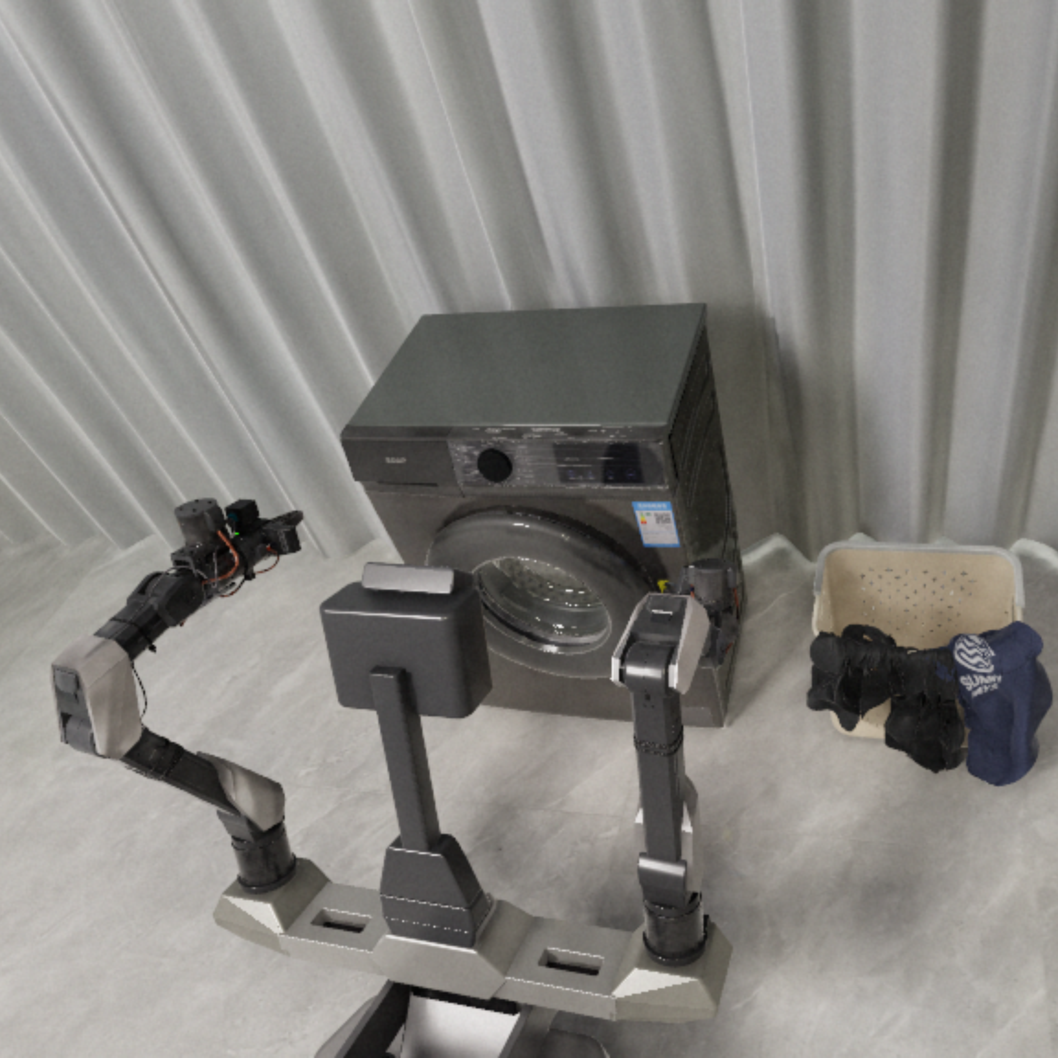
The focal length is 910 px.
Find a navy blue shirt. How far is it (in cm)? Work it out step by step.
Location: (1014, 682)
Endpoints: (964, 713), (1052, 694)
Span in the image = sqrt((1052 - 964)**2 + (713 - 694)**2) = 90 px
True span ~ 16.1 cm
Distance from the camera = focal length * true span / span in the image = 910 * 16.1 / 90 = 162.8 cm
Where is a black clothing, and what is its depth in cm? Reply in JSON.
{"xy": [849, 676], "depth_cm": 171.1}
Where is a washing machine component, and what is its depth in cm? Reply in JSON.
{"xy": [403, 447], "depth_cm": 156.9}
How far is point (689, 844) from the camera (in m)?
1.171
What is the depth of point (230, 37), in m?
1.627
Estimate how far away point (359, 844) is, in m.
1.981
